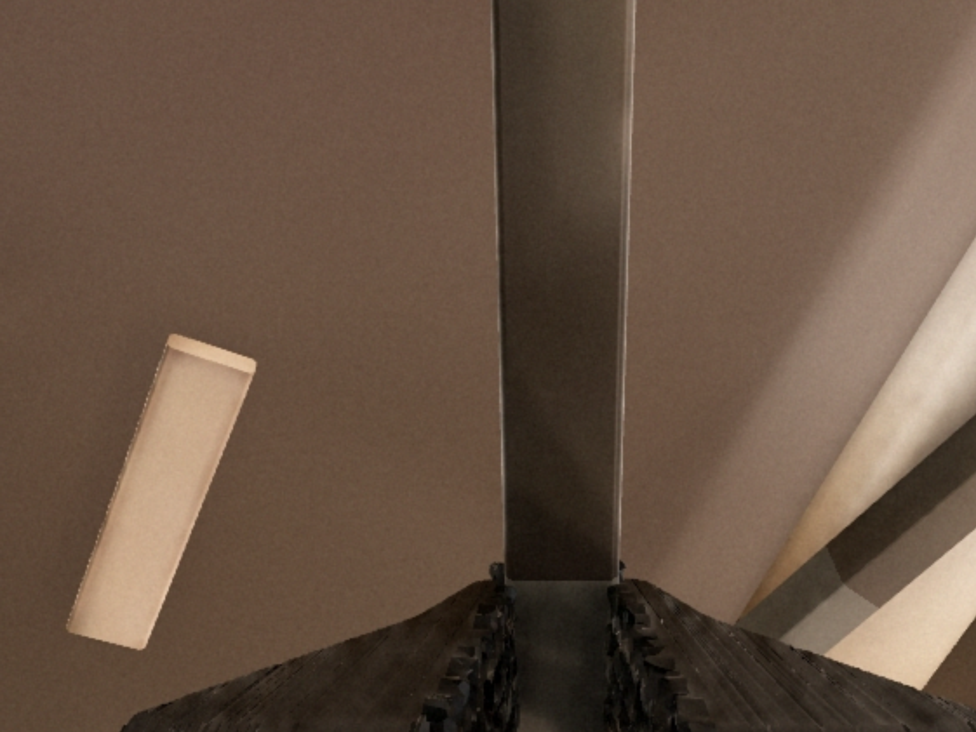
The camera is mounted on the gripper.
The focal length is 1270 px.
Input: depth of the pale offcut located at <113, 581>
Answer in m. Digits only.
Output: 0.282
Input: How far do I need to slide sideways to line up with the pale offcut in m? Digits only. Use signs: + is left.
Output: +0.099
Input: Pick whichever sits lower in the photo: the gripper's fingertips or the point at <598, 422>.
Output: the gripper's fingertips
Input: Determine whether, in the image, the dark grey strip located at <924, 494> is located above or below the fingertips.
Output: above
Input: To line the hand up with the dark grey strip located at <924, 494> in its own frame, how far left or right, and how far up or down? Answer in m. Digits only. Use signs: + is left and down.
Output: (-0.077, +0.032)
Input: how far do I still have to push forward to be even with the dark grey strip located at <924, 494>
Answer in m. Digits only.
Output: 0.107
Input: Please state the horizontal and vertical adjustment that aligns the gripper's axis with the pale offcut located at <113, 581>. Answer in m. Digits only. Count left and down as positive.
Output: (+0.099, +0.057)
